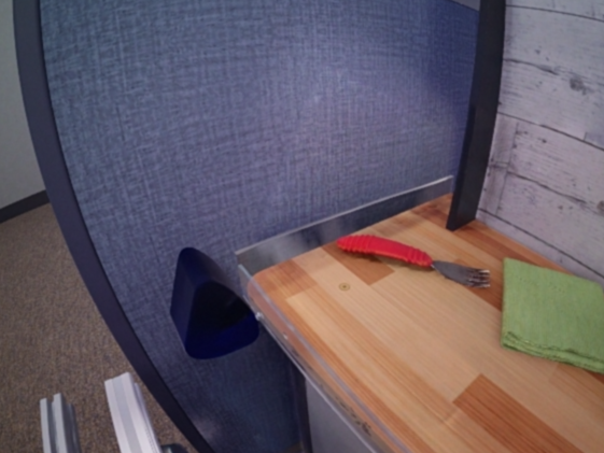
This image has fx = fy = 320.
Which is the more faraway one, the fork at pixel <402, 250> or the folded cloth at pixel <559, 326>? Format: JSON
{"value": "fork"}
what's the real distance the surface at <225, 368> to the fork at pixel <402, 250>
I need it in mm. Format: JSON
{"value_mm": 224}
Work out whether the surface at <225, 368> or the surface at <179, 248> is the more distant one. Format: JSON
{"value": "surface at <225, 368>"}
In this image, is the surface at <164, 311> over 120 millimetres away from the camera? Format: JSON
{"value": true}
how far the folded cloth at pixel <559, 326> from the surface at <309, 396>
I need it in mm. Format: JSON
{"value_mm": 220}
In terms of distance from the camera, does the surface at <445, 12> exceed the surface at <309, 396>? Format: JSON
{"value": true}
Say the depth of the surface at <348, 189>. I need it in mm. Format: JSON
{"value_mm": 329}
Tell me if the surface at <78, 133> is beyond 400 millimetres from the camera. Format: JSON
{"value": false}
